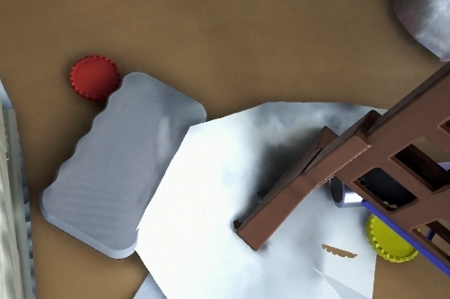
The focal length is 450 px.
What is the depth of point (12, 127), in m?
0.257
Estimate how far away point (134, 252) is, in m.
0.246
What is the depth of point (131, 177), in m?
0.245
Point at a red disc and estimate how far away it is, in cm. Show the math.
Location: (98, 74)
Edges: (70, 78), (120, 78)
Apparent span = 120 - 70 = 50 px
True span ≈ 3.2 cm
Depth = focal length · true span / apparent span = 450 · 3.2 / 50 = 28.8 cm
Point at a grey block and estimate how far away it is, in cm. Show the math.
Location: (105, 159)
Edges: (78, 239), (163, 83)
Apparent span = √((163 - 78)² + (239 - 83)²) = 178 px
True span ≈ 10.5 cm
Depth = focal length · true span / apparent span = 450 · 10.5 / 178 = 26.5 cm
